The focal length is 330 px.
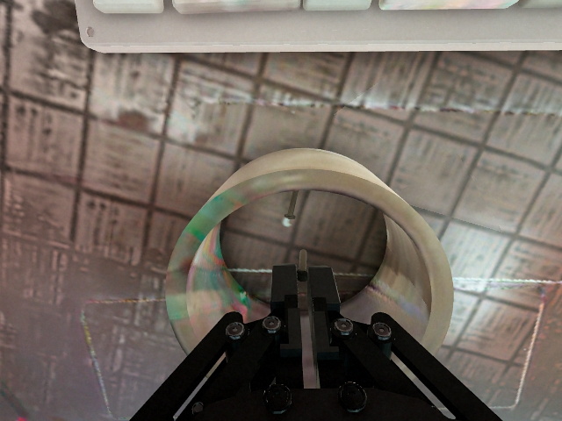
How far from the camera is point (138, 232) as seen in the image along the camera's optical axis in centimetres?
15.8

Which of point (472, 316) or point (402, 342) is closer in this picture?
point (402, 342)

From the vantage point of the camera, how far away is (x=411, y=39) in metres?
0.116

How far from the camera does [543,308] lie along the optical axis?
0.558ft

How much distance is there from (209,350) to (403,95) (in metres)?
0.122

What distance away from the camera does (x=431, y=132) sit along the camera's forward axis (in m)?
0.144

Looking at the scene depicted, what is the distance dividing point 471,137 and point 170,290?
0.137 meters

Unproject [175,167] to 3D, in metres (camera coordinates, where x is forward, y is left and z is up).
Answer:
(0.149, 0.047, 0.019)

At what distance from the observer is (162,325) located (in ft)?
0.569

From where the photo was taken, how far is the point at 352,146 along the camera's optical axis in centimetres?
14.6

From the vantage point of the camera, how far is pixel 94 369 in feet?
0.597

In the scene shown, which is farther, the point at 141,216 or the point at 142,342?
the point at 142,342

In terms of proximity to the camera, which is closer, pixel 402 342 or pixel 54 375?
pixel 402 342

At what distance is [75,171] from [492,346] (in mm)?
225

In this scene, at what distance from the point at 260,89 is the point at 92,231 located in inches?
4.04

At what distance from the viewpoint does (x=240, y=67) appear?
5.38 inches

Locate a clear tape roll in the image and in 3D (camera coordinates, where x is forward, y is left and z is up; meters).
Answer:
(194, 299), at (0.118, 0.031, -0.032)

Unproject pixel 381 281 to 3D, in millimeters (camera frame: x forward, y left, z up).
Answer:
(155, -47, -33)
